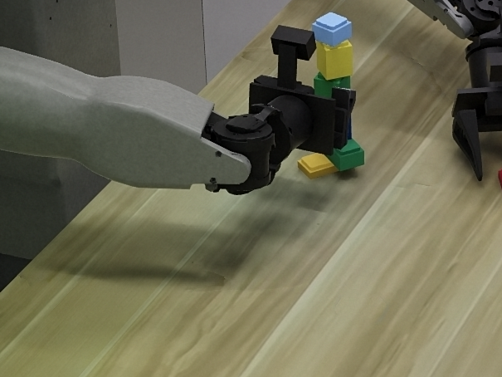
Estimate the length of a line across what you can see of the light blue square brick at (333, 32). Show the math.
Actual span ~ 3.7 cm
Opposite edges: (324, 15), (339, 43)
Apparent span = sqrt((339 - 324)**2 + (43 - 15)**2) = 32 px
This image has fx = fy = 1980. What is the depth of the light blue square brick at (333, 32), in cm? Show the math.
Depth = focal length * actual span / apparent span = 1980 * 3.7 / 32 = 228.9 cm
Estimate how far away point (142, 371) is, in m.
1.969
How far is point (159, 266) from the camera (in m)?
2.127
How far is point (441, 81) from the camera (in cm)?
248.2
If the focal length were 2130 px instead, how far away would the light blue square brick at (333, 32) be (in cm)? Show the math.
Depth = focal length * actual span / apparent span = 2130 * 3.7 / 32 = 246.3 cm
